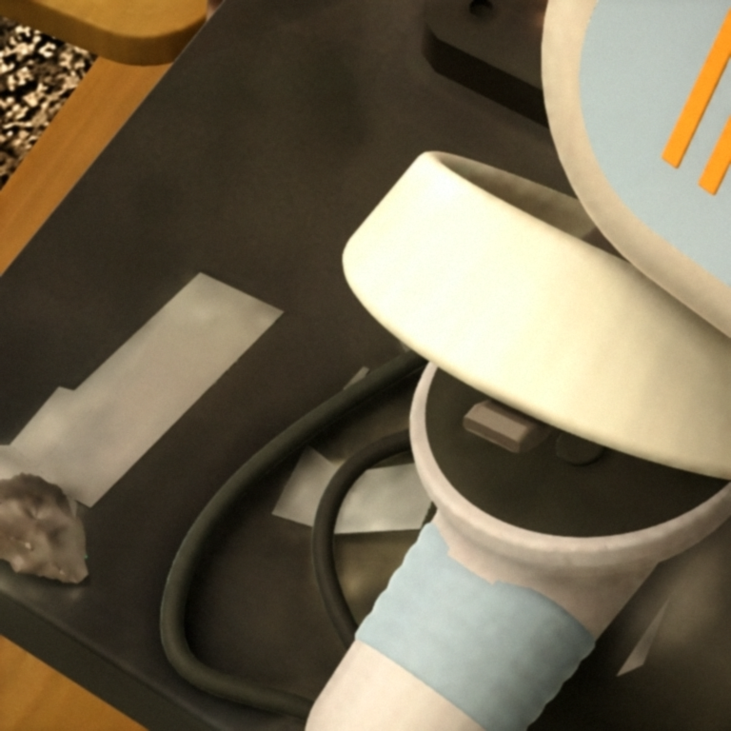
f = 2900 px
1. which is deeper the point at <561, 580> or the point at <71, 91>
The point at <71, 91>
2. Check if the point at <30, 185> is closer to camera than the point at <342, 218>.
No
3. Work out how far the point at <125, 670> is from the point at <342, 218>. In mm, please. Don't use digits.
One hundred sixteen millimetres
4. distance from camera to the point at <214, 677> in mm? Don't use digits.
Five hundred sixty-nine millimetres
5. is the point at <108, 439> closer than 1000 millimetres to the camera
Yes
6. Tell me the distance from the viewpoint to the point at <125, 670>. In mm, please. Don't use digits.
Five hundred seventy-six millimetres
